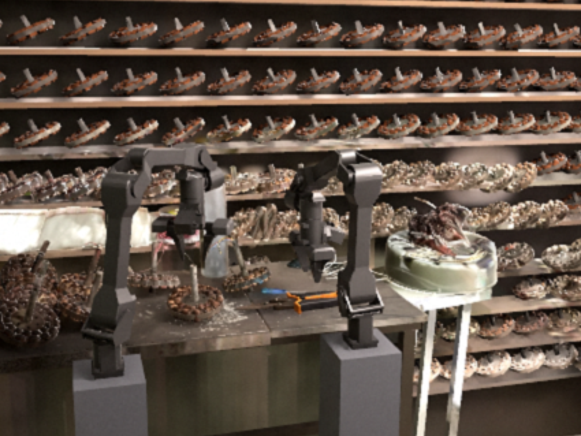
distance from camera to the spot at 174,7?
Roughly 2.12 meters.

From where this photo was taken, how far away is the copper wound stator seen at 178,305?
Roughly 1.79 meters.

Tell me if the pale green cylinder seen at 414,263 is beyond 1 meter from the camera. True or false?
True.

